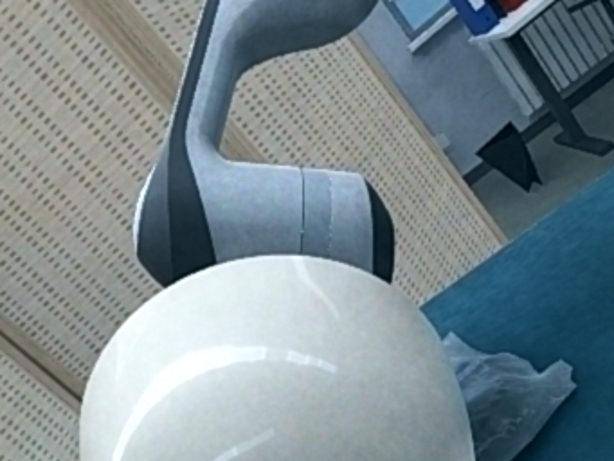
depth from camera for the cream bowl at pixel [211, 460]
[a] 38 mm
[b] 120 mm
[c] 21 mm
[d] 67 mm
b

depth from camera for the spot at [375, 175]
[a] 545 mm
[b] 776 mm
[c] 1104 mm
c

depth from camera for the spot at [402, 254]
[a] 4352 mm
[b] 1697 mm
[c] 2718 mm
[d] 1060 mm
d

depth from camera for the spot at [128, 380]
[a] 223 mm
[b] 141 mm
b

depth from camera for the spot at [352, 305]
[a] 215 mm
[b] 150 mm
b

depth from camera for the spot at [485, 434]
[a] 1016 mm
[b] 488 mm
b

